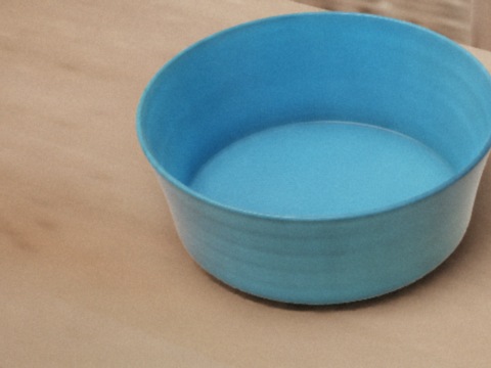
Looking at this photo, what's the depth of the blue bowl in centimeters? 46.3 centimetres.
Planning a pinch grasp on the blue bowl: how wide is it in centimeters? 11.0 centimetres.
